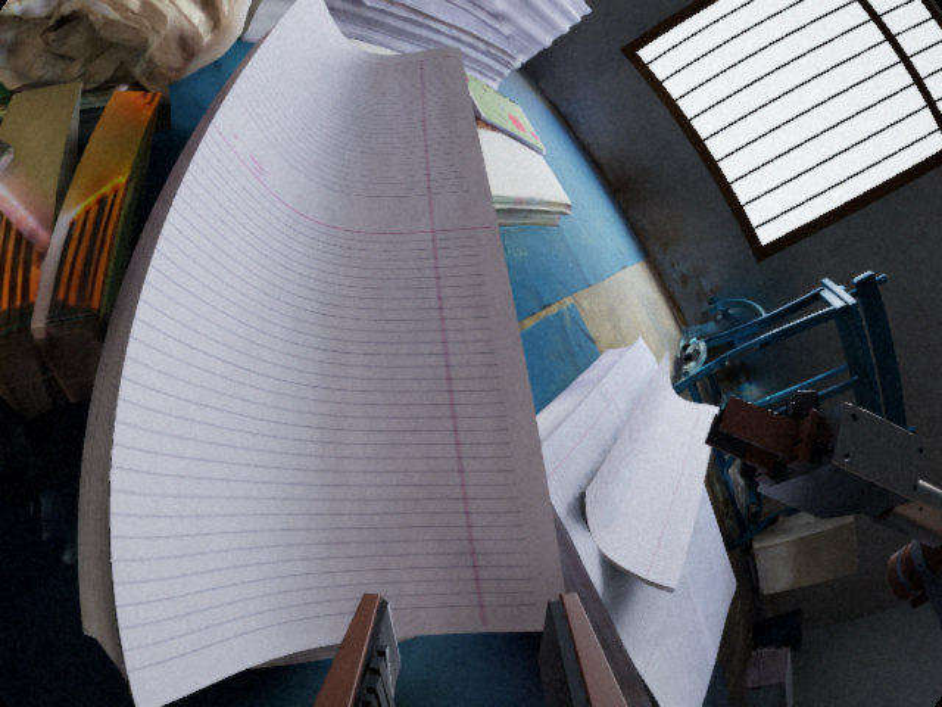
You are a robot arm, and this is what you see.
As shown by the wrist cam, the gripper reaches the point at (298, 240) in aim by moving up.
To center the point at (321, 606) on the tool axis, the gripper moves 7.7 cm to the left and 7.3 cm down.
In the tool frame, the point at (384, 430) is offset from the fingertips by 5.0 cm to the left, 0.3 cm up and 14.3 cm forward.
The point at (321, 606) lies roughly 12.9 cm from the fingertips.
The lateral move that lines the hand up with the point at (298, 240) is 11.3 cm to the left.
